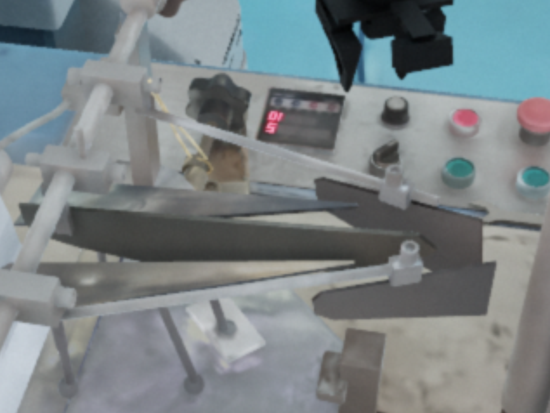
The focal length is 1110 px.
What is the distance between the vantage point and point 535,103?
1008mm

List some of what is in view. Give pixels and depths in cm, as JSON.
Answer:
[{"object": "curved grey cable", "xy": [32, 127], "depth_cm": 78.4}, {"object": "red stop button", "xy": [535, 115], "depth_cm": 99.8}]

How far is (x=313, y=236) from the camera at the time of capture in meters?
0.66

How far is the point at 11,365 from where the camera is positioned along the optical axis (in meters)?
0.85

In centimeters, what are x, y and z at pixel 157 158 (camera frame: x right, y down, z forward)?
(-9.4, -3.8, 87.8)

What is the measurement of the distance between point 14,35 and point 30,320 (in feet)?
3.16

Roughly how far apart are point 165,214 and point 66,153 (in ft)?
0.23

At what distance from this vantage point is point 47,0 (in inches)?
55.41

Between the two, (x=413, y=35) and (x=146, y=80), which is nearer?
(x=146, y=80)

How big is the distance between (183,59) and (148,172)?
0.84m

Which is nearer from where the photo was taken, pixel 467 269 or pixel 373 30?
pixel 467 269

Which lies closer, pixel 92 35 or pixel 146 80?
pixel 146 80

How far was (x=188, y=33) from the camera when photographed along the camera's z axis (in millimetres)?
1707

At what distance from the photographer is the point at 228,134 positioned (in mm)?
699

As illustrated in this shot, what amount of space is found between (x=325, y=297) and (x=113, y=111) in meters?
0.27

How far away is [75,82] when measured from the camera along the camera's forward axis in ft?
2.33

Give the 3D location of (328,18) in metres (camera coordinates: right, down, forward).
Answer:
(0.046, -0.160, 0.946)

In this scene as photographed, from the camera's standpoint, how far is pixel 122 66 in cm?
70.4
